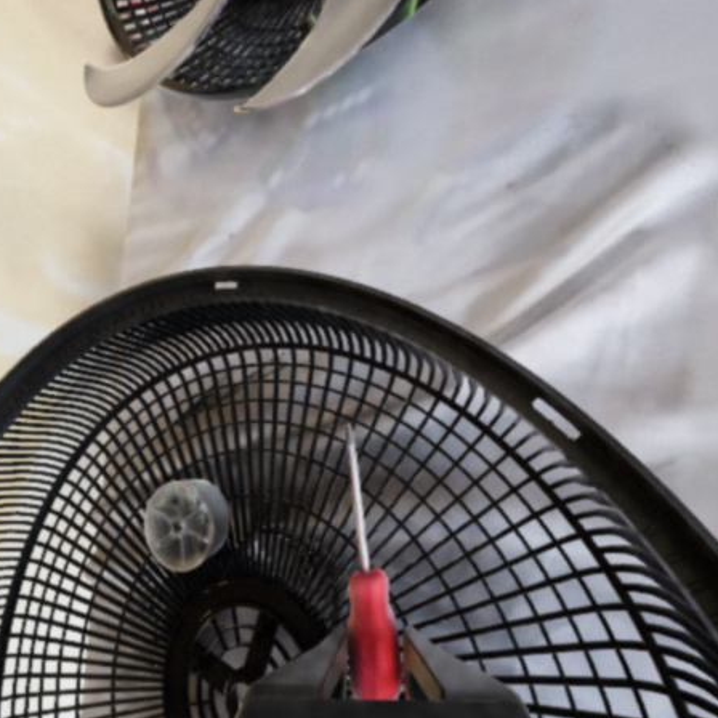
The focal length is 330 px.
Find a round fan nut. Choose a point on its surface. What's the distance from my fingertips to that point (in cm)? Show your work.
Where the fingertips would meet: pixel (374, 641), depth ≈ 14.7 cm
Round fan nut: pixel (173, 531), depth ≈ 19.8 cm
Ahead = object depth − fingertip depth = 19.8 − 14.7 = 5.1 cm
Right of the fingertips ≈ -11.9 cm
Down from the fingertips ≈ -2.8 cm
Distance = √(ahead² + right² + down²) = √(5.1² + (-11.9)² + (-2.8)²) = 13.2 cm
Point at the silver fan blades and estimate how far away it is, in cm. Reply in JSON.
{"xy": [345, 26], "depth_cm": 15.3}
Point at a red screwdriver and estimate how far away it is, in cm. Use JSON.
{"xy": [372, 645], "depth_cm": 13.4}
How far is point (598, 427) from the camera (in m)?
0.084
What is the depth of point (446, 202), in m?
0.200
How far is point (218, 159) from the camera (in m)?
0.278
